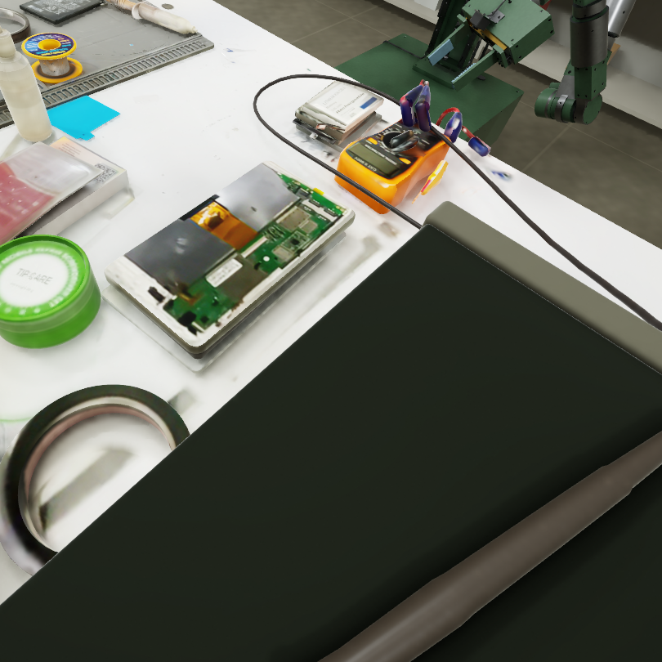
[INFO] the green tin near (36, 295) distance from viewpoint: 274 millimeters.
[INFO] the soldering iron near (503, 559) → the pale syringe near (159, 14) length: 666 millimeters.
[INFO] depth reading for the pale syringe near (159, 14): 524 millimeters.
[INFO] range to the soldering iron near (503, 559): 115 millimeters.
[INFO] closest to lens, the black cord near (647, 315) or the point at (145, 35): The black cord near (647, 315).
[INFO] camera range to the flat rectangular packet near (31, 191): 322 millimeters.
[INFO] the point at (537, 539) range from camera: 120 millimeters.
